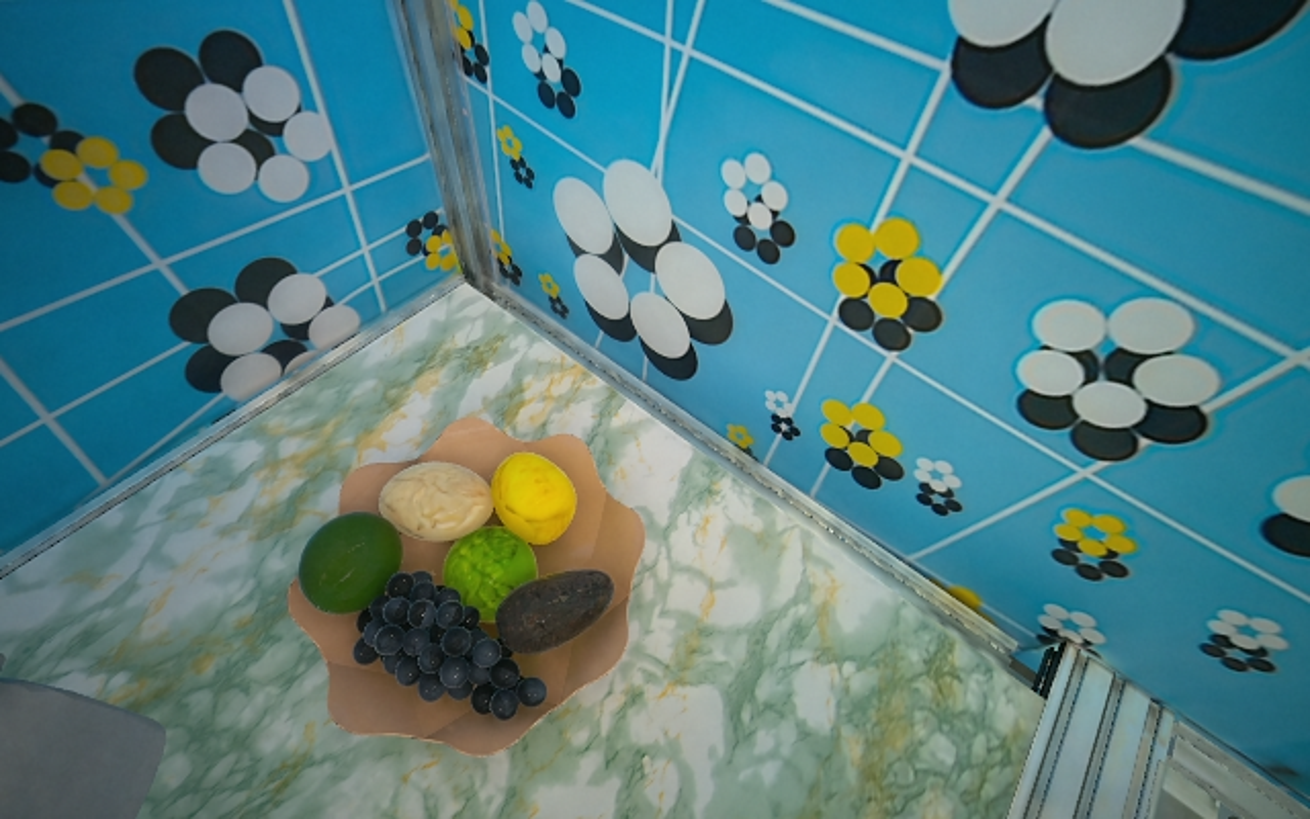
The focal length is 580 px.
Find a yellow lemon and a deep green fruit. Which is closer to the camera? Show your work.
Yellow lemon: at (539, 496), depth ≈ 43.7 cm
Deep green fruit: at (346, 586), depth ≈ 39.1 cm
Depths: 39.1 < 43.7
Answer: deep green fruit
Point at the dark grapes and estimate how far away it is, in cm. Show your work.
Location: (439, 662)
Edges: (370, 605), (542, 702)
Size in pixels = √((542 - 370)² + (702 - 605)²) = 197 px
Physical size ≈ 13.7 cm
Depth = focal length × physical size / size in pixels = 580 × 13.7 / 197 = 40.3 cm
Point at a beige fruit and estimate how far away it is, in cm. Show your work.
Location: (434, 490)
Edges: (379, 501), (493, 501)
Size in pixels = 493 - 379 = 114 px
Physical size ≈ 8.5 cm
Depth = focal length × physical size / size in pixels = 580 × 8.5 / 114 = 43.2 cm
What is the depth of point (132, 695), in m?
0.42
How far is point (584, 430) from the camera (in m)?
0.58
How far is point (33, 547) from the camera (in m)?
0.49
